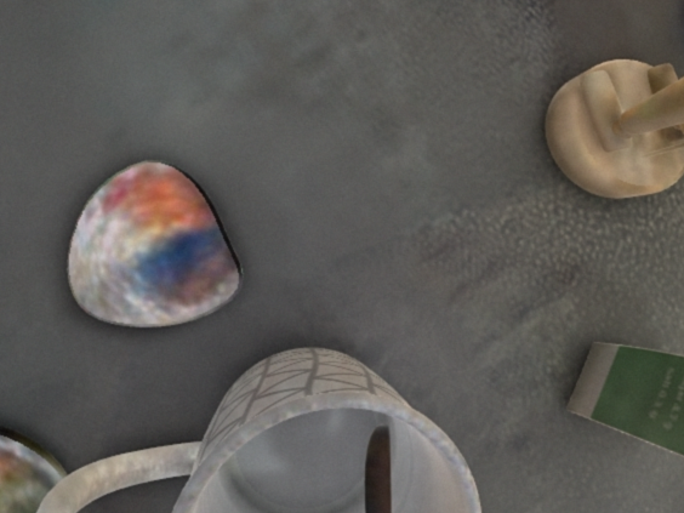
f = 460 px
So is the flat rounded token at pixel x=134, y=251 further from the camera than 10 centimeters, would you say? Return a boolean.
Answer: True
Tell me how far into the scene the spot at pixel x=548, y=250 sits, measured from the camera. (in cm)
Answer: 21.8 centimeters
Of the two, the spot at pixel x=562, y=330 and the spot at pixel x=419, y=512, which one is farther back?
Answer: The spot at pixel x=562, y=330
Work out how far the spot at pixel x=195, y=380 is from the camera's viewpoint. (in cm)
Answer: 19.0 centimeters
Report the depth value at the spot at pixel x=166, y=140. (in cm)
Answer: 19.5 centimeters
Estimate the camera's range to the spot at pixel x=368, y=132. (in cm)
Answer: 20.8 centimeters
